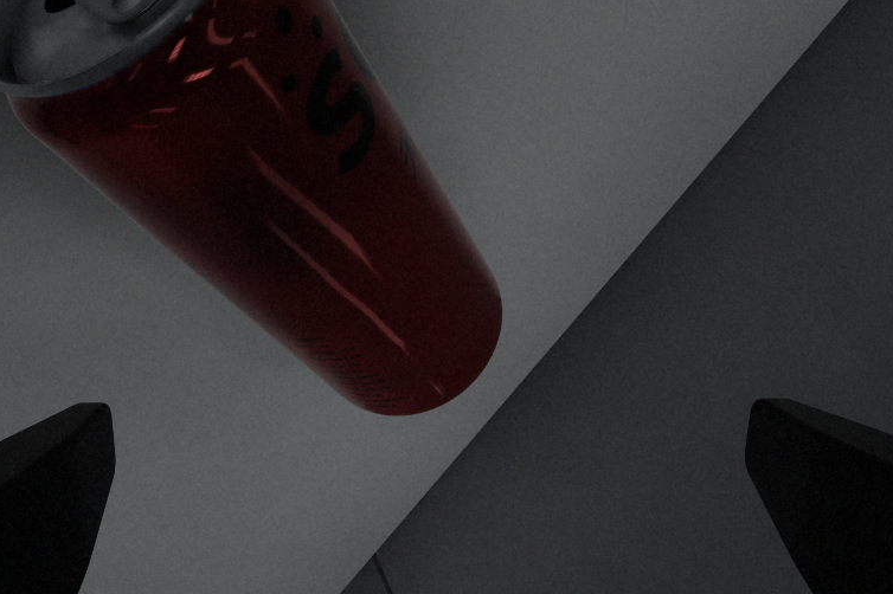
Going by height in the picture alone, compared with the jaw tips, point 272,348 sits higher.
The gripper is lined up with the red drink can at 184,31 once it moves 35 millimetres left and 53 millimetres up.
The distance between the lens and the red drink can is 115 millimetres.
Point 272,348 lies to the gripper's left.
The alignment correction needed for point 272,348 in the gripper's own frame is 35 millimetres left and 53 millimetres down.
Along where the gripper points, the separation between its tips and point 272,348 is 149 millimetres.
